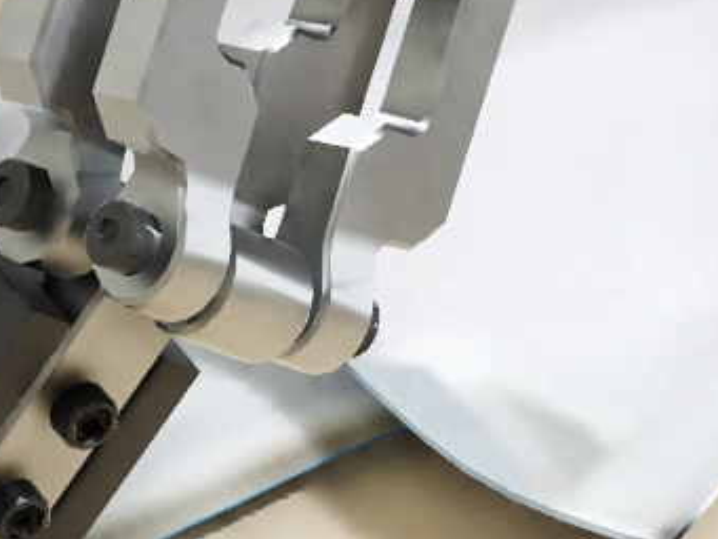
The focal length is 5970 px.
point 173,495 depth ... 20.8 in
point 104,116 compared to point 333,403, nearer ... Point 104,116
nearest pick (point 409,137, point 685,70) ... Point 409,137
